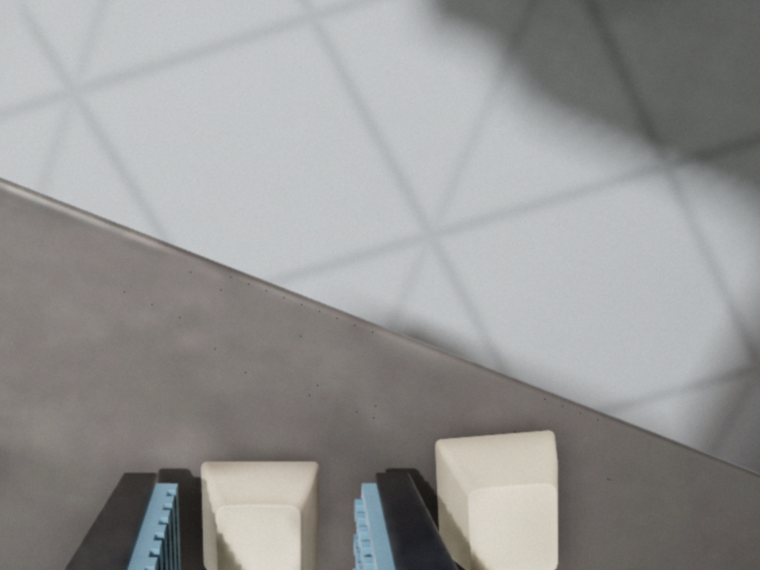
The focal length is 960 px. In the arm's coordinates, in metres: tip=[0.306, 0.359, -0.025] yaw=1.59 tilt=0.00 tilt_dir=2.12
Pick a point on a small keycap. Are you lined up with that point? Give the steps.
Small keycap: pixel (282, 504)
Spot straight below the gripper: (267, 536)
Error right in the image ≈ 0.002 m
Error up in the image ≈ 0.005 m
Image right, in the arm's axes = (cos(yaw), sin(yaw)) = (cos(1.59), sin(1.59)) = (-0.019, 1.000)
Image up, in the arm's axes = (-sin(yaw), cos(yaw)) = (-1.000, -0.019)
Move = error right × image right + error up × image up = 0.002 × (-0.019, 1.000) + 0.005 × (-1.000, -0.019) = (-0.005, 0.002) m
Goal = tip + move = (0.306, 0.359) + (-0.005, 0.002) = (0.301, 0.361) m
Length of the move = √((-0.005)² + 0.002²) = 0.005 m
Lined up (within 0.02 m)? 0.005 < 0.02, so yes
